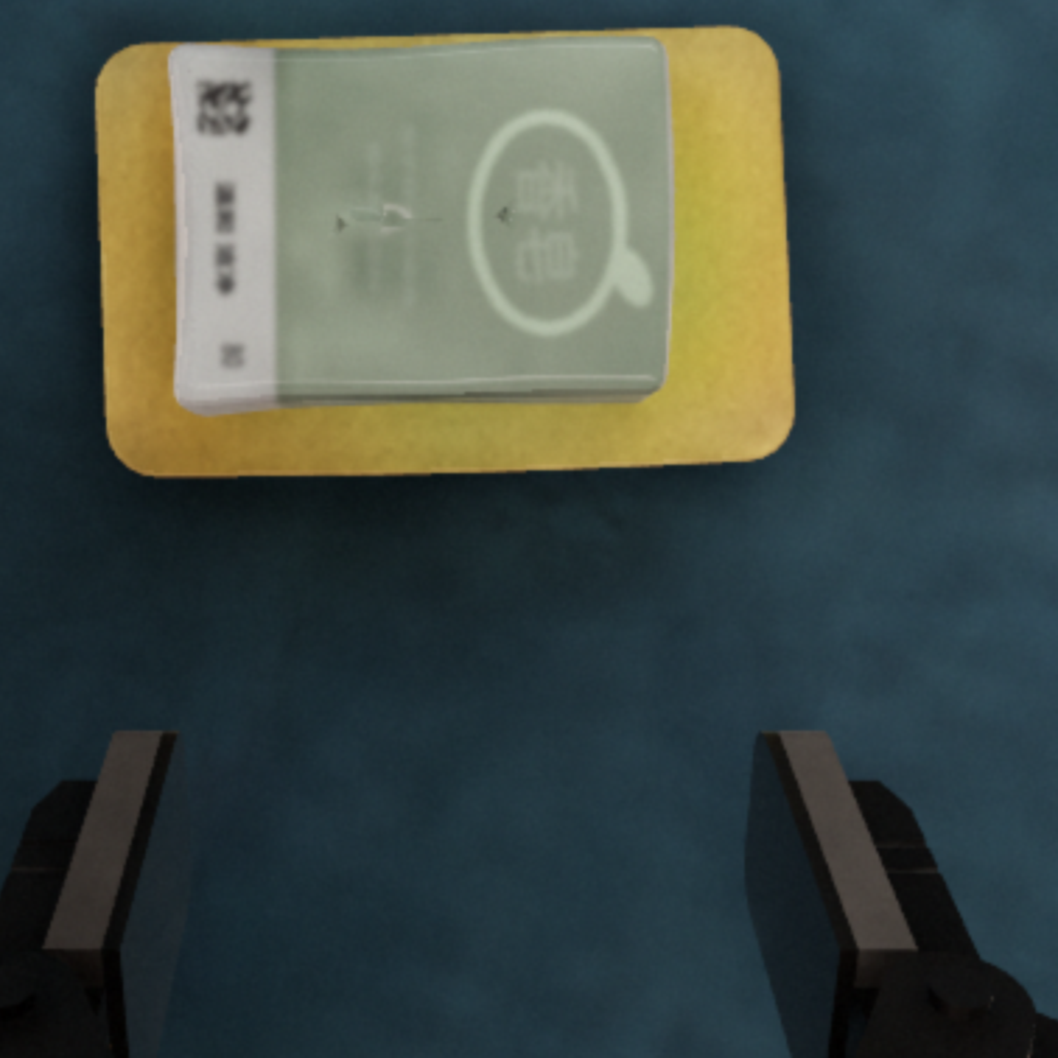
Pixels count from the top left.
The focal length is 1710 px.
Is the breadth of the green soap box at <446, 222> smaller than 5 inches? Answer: Yes
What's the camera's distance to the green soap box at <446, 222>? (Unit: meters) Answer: 0.247
